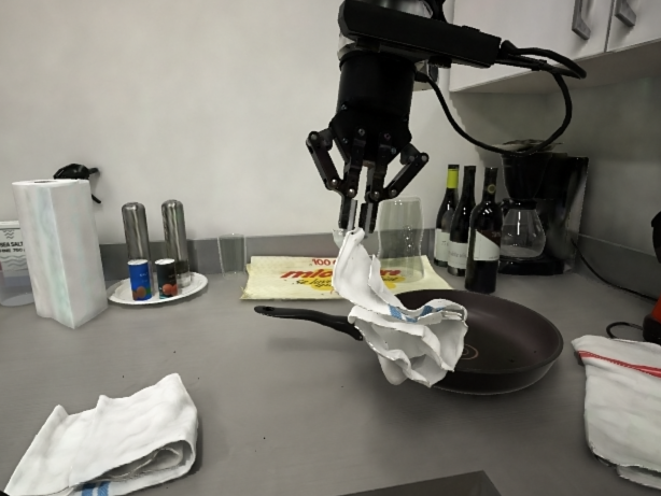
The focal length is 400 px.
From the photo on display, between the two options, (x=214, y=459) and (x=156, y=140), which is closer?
(x=214, y=459)

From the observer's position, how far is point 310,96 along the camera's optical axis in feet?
3.522

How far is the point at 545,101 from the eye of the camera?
1.205m

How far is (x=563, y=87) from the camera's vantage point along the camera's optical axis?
0.338 metres

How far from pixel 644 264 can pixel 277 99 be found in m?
0.976

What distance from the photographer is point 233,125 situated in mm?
1055

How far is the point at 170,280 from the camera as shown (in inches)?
36.40

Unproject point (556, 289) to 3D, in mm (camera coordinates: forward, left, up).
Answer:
(988, -561, -104)

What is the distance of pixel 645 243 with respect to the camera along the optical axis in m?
0.924

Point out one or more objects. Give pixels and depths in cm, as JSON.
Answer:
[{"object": "wine bottle", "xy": [484, 278], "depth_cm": 94.9}, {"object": "cream printed cloth", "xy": [318, 280], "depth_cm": 104.6}, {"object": "drinking glass", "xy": [233, 259], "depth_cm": 105.4}, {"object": "paper towel roll", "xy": [66, 259], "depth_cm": 77.0}, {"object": "folded white towel", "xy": [139, 450], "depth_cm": 43.3}]

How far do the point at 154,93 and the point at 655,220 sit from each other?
44.47 inches

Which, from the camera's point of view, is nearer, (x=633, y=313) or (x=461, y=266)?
(x=633, y=313)

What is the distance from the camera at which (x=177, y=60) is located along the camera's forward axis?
99.3 centimetres

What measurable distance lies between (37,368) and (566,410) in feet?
2.667

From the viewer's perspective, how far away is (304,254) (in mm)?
1162

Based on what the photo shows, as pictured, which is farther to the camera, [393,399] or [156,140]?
[156,140]

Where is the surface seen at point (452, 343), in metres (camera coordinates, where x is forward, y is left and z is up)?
(0.391, -0.120, -0.094)

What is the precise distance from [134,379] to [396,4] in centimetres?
62.2
